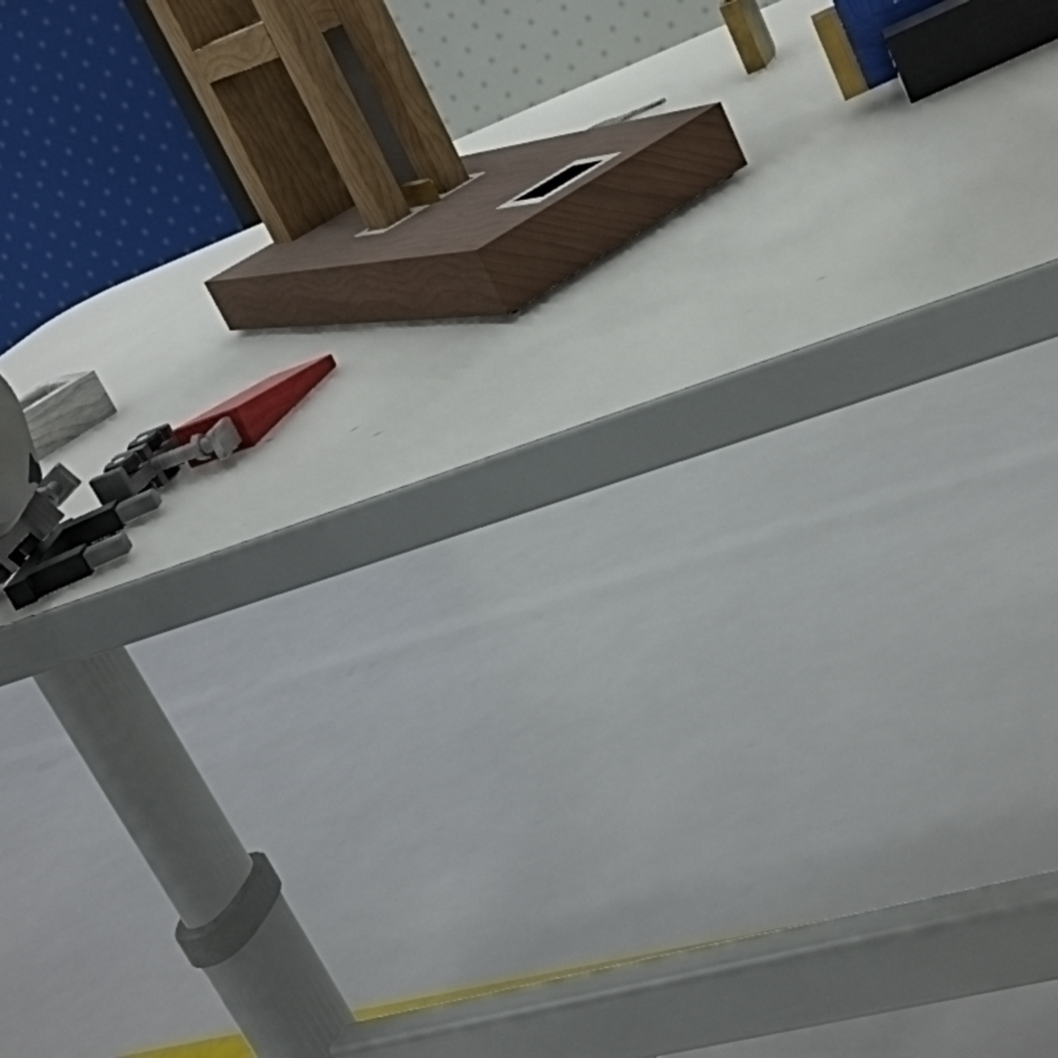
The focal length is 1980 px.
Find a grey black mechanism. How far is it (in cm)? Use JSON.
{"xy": [146, 451], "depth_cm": 65.5}
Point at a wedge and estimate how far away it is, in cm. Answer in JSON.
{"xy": [265, 407], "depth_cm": 66.3}
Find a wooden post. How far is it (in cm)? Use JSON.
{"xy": [382, 205], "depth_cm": 76.6}
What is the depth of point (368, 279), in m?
0.722
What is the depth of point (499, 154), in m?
0.809
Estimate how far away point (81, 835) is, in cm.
220.3
